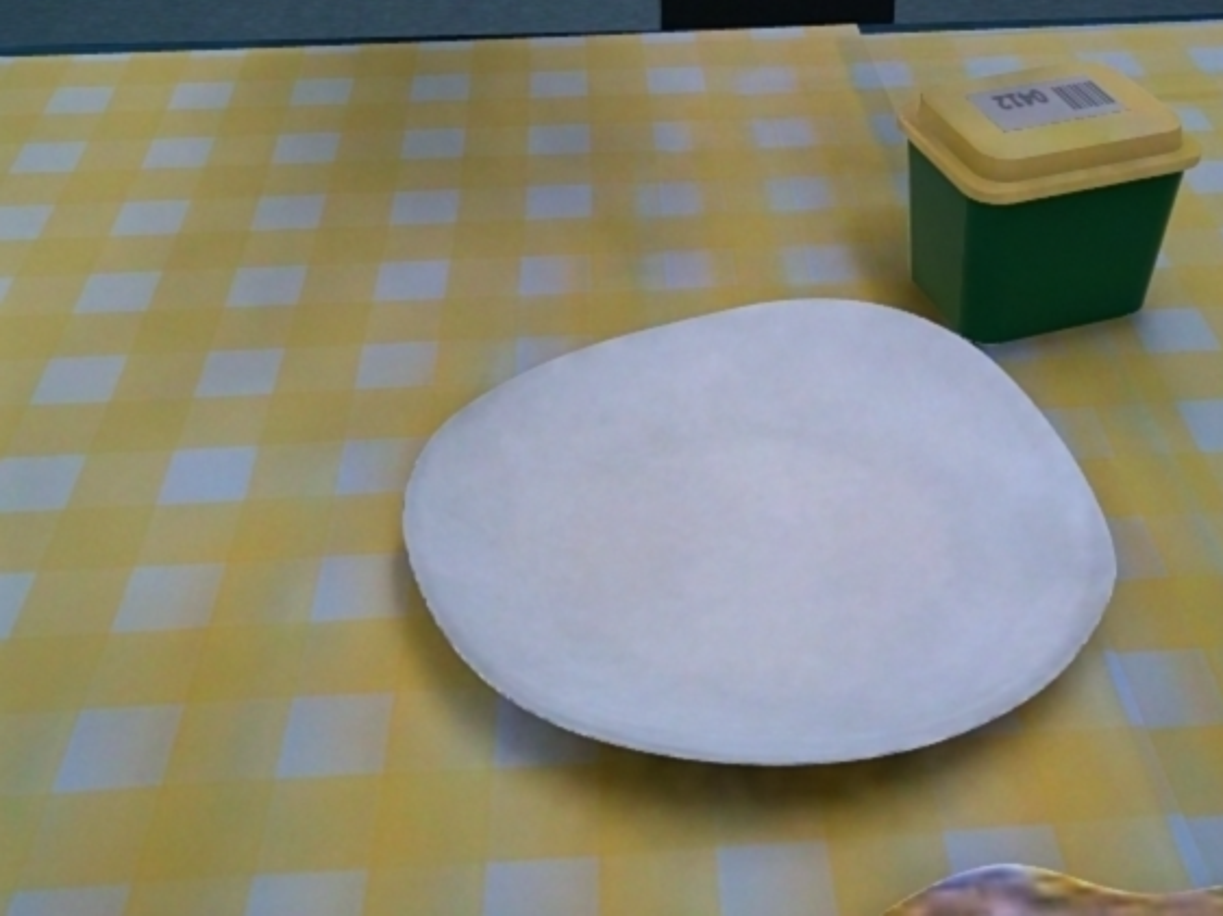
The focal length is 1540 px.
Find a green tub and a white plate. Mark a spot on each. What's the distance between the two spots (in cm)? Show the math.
Green tub: at (1084, 257), depth ~ 52.5 cm
White plate: at (799, 608), depth ~ 43.0 cm
Difference in the image plane ~ 14.8 cm
Depth difference = 52.5 - 43.0 = 9.5 cm
Total distance = sqrt(difference in the image plane**2 + depth difference**2) = sqrt(14.8**2 + 9.5**2) = 17.6 cm
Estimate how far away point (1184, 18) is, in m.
0.766
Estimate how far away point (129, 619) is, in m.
0.433
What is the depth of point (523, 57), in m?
0.734
